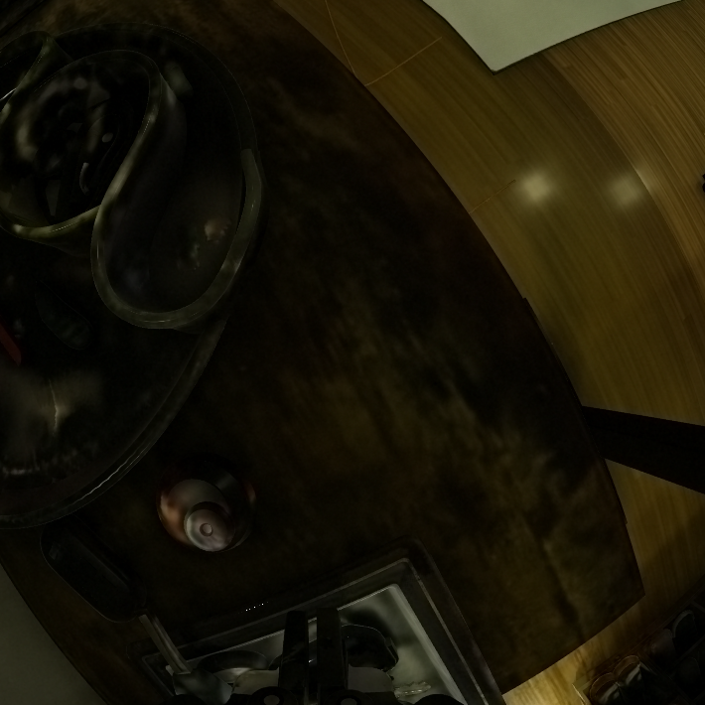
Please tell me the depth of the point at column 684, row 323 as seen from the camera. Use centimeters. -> Around 96.2cm.
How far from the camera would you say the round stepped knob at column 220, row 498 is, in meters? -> Roughly 0.153m.
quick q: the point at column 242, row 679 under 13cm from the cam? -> yes
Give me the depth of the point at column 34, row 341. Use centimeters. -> About 16.9cm.
